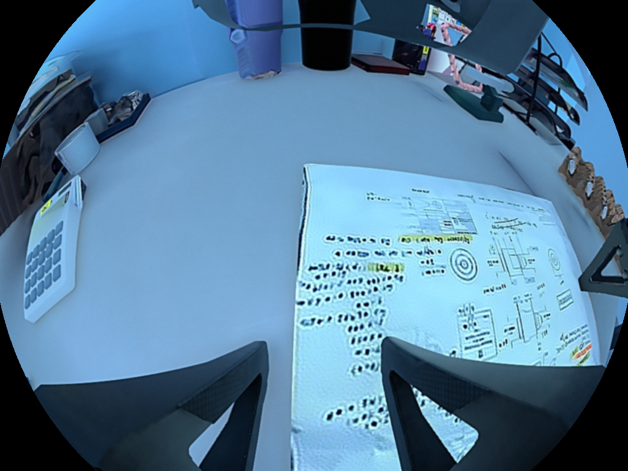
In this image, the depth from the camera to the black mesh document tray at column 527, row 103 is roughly 29.6 cm.
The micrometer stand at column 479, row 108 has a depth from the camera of 24.4 cm.
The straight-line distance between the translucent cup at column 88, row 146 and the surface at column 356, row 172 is 34.0 cm.
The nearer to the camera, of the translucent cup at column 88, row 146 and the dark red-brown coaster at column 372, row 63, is the translucent cup.
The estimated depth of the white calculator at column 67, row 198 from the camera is 12.1 cm.
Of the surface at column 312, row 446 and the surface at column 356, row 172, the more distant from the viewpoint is the surface at column 356, row 172.
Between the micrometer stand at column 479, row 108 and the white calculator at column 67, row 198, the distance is 55.9 cm.
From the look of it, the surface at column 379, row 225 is 12.8 cm from the camera.
